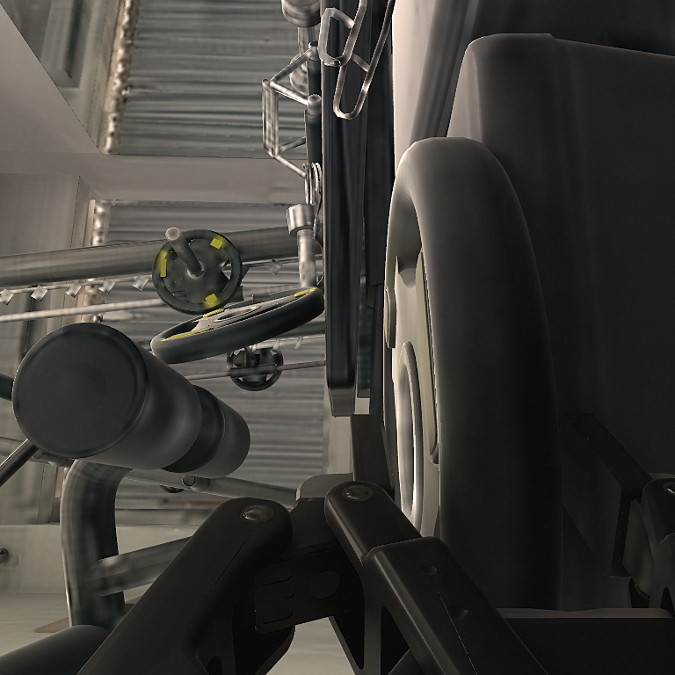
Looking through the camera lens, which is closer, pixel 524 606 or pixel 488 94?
pixel 524 606

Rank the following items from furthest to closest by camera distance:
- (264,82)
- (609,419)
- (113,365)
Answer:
(264,82), (113,365), (609,419)

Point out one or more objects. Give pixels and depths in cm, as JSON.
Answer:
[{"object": "weight plate", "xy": [207, 340], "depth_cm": 85.2}, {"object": "silver spring barbell clip", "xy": [342, 61], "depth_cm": 28.1}]

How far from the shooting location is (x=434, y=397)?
0.516ft

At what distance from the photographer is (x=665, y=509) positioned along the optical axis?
0.387 ft

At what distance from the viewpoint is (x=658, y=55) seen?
0.224 m

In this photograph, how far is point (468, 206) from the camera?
163 mm

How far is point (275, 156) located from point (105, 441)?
2.293ft

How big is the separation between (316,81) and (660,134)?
3.411ft

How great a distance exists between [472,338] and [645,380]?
0.077 meters

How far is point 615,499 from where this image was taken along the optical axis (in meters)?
0.135

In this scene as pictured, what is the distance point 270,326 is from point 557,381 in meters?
0.690

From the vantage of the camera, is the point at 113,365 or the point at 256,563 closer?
the point at 256,563

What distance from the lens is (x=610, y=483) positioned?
13.7cm

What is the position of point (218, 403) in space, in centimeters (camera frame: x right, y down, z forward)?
(-19.6, 10.9, 109.2)

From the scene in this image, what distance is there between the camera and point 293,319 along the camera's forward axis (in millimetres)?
881

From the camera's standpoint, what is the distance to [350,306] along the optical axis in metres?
0.878

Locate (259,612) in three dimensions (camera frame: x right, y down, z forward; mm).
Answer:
(-14, 48, 116)
